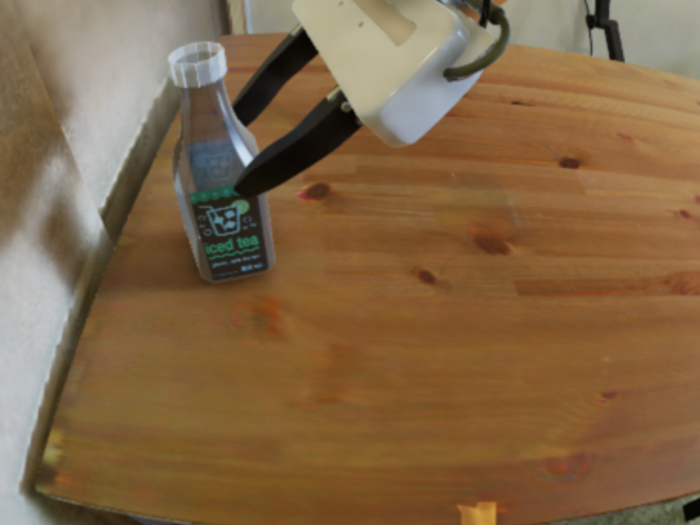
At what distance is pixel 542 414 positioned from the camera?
0.32m

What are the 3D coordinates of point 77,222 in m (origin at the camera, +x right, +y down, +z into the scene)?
(-0.252, -0.037, 0.391)

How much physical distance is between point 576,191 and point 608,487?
1.049 feet

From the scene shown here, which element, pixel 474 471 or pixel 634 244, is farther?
pixel 634 244

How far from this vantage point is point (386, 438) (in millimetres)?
306

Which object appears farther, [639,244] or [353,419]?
[639,244]

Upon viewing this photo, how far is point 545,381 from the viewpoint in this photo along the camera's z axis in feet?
1.10

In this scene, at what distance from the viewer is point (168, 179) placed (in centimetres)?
47.8

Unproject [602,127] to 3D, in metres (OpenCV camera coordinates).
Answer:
(0.352, -0.186, 0.581)

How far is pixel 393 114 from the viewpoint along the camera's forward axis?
0.23m

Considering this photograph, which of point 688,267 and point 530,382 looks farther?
point 688,267

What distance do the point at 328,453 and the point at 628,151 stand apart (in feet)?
1.74

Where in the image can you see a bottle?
(208, 157)

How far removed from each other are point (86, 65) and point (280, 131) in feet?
0.77

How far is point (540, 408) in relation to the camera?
0.32 m

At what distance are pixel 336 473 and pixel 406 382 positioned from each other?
84mm

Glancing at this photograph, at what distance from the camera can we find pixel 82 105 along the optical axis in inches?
16.11

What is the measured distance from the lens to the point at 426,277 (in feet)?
1.31
